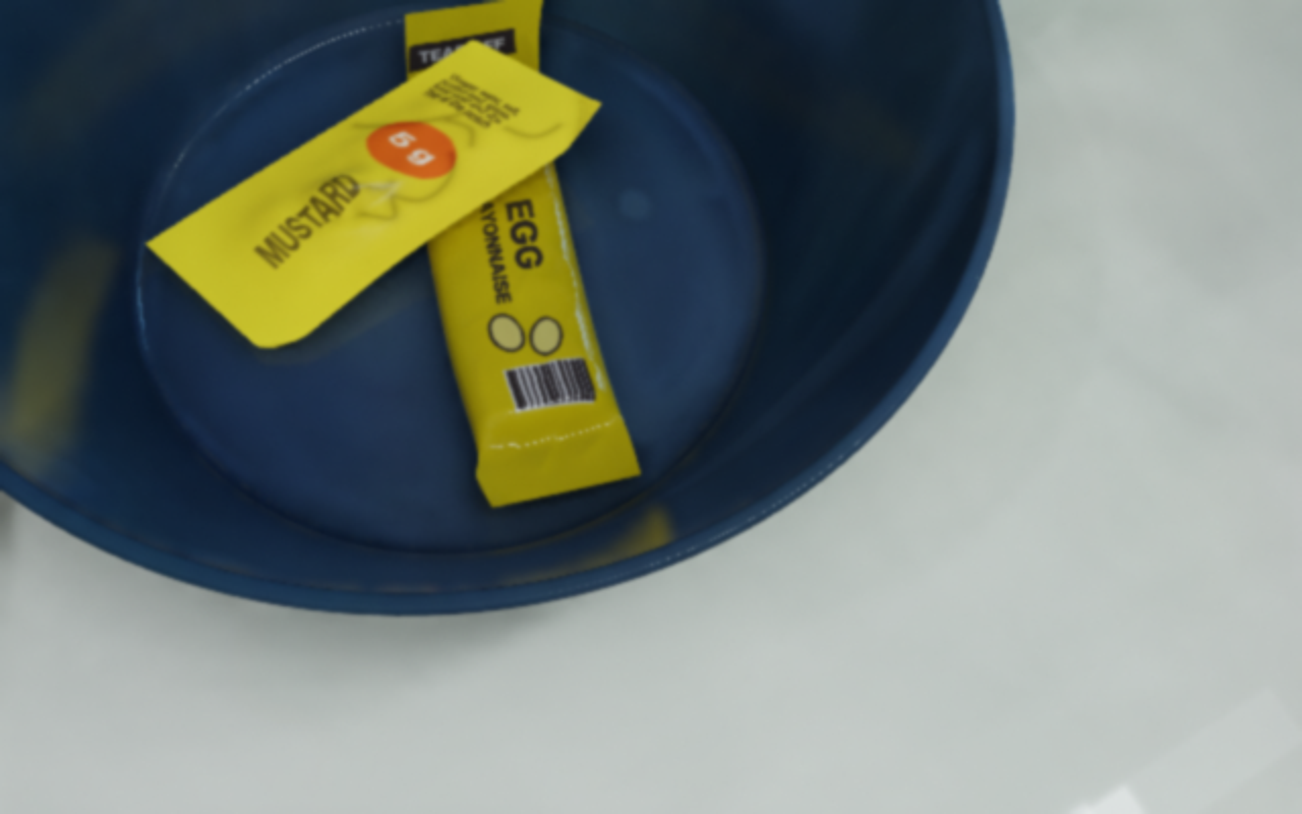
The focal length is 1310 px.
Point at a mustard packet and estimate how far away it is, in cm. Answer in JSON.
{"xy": [234, 251], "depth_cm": 24.4}
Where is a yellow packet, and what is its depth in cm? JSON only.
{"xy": [489, 328], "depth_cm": 24.0}
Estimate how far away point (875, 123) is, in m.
0.23
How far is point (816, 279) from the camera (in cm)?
23.6
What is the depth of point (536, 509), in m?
0.23
